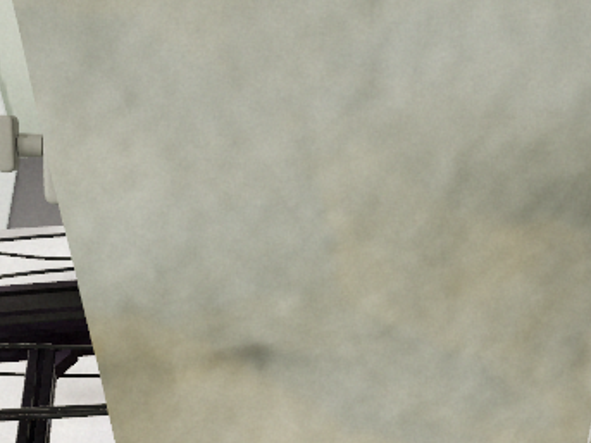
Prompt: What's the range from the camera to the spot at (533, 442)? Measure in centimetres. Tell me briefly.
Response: The range from the camera to the spot at (533, 442) is 4.8 centimetres.

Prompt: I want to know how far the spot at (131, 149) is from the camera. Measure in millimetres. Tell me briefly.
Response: The z-distance from the camera to the spot at (131, 149) is 37 millimetres.

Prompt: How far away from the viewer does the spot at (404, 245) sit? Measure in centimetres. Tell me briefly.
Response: The estimated depth of the spot at (404, 245) from the camera is 4.0 centimetres.

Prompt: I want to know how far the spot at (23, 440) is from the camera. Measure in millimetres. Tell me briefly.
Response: The spot at (23, 440) appears at a camera distance of 1527 millimetres.

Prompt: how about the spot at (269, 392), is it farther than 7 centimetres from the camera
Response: no

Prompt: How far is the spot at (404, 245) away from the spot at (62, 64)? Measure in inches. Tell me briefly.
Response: The distance from the spot at (404, 245) to the spot at (62, 64) is 0.5 inches.

